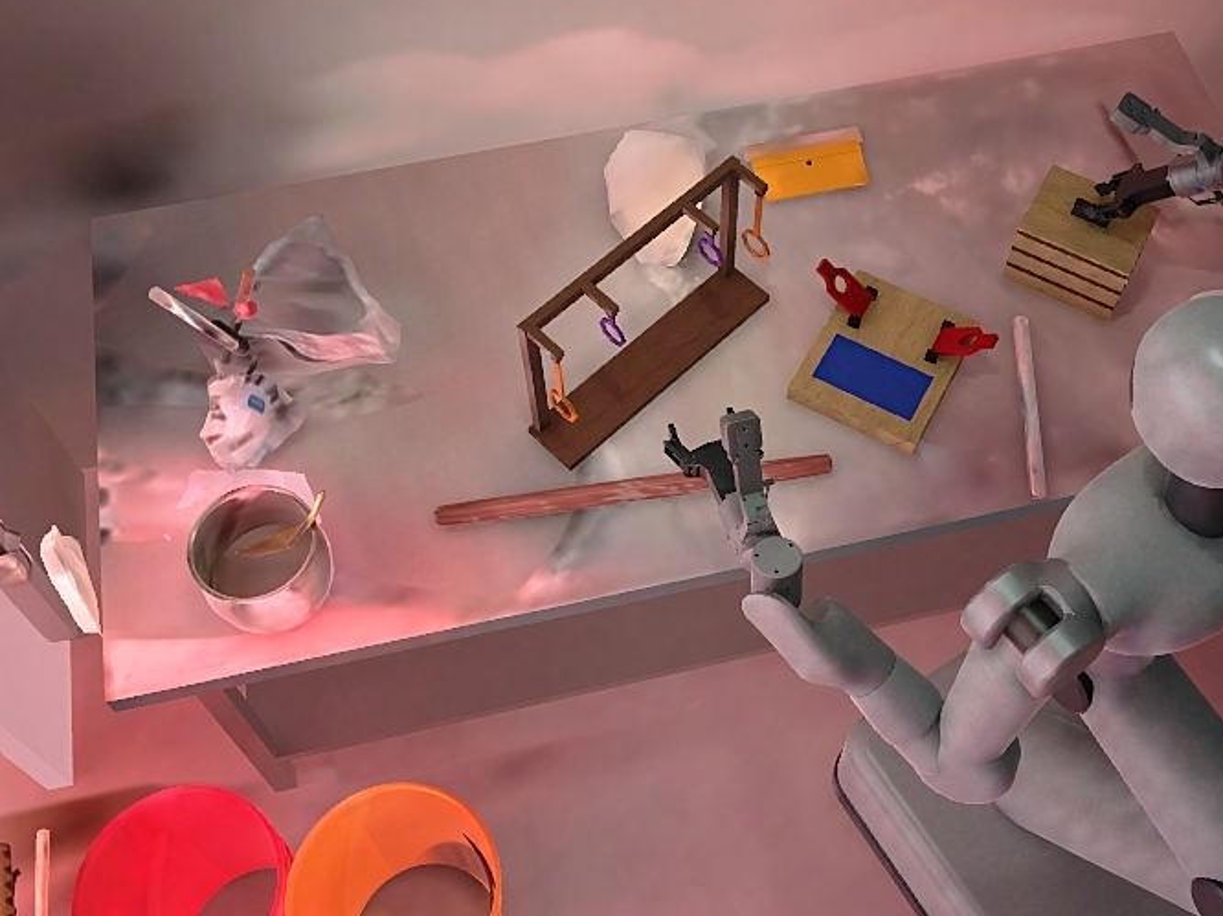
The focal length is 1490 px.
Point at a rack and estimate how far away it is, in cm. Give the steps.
Location: (689, 331)
Opposite edges: (530, 409), (761, 211)
Apparent span = √((761 − 530)² + (409 − 211)²) = 304 px
Physical span ≈ 42.3 cm
Distance = focal length × physical span ÷ apparent span = 1490 × 42.3 ÷ 304 = 207.3 cm
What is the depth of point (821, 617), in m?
1.69
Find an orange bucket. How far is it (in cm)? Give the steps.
Location: (329, 852)
Opposite edges: (285, 902), (501, 902)
Apparent span = 501 − 285 = 216 px
Physical span ≈ 30.9 cm
Distance = focal length × physical span ÷ apparent span = 1490 × 30.9 ÷ 216 = 213.2 cm
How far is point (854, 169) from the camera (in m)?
2.38
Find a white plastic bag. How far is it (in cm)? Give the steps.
Location: (239, 428)
Opposite edges: (207, 382), (274, 449)
Apparent span = √((274 − 207)² + (449 − 382)²) = 95 px
Physical span ≈ 12.9 cm
Distance = focal length × physical span ÷ apparent span = 1490 × 12.9 ÷ 95 = 202.3 cm
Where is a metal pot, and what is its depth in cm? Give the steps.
Location: (267, 577)
Opposite edges: (260, 485), (260, 632)
Apparent span = 632 − 485 = 147 px
Physical span ≈ 19.1 cm
Distance = focal length × physical span ÷ apparent span = 1490 × 19.1 ÷ 147 = 193.6 cm
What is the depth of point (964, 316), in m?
2.20
